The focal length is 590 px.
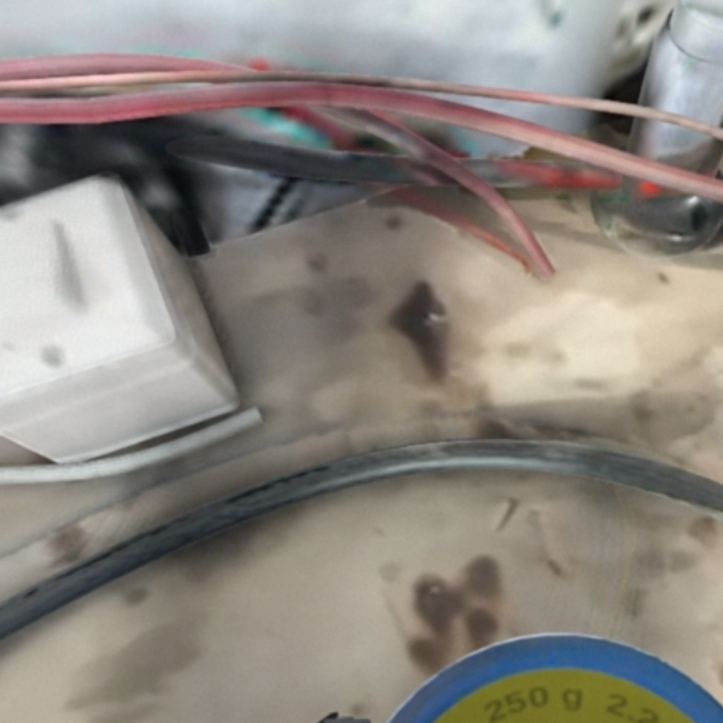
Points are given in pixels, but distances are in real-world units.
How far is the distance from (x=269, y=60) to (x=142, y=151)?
0.04 m

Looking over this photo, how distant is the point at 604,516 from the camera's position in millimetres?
160

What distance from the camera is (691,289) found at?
190mm

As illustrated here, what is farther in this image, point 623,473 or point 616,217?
point 616,217

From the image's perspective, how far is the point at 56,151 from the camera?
0.630ft

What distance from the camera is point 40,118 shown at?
0.15 m

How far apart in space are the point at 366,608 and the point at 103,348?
0.310ft

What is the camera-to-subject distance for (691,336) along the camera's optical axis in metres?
0.18

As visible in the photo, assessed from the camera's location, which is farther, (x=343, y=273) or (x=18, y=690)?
(x=343, y=273)

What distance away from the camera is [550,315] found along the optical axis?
195mm

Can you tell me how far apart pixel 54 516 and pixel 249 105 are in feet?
0.42

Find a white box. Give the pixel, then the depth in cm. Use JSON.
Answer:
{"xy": [47, 299], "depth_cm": 17.8}

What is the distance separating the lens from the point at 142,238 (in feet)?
0.61

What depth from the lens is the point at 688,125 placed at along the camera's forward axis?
0.13m

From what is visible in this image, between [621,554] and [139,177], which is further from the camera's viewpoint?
[139,177]

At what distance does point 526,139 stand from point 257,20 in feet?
0.26

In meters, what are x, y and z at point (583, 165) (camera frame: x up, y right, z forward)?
(0.063, 0.075, 0.199)

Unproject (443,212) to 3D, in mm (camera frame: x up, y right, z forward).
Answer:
(50, 32, 222)
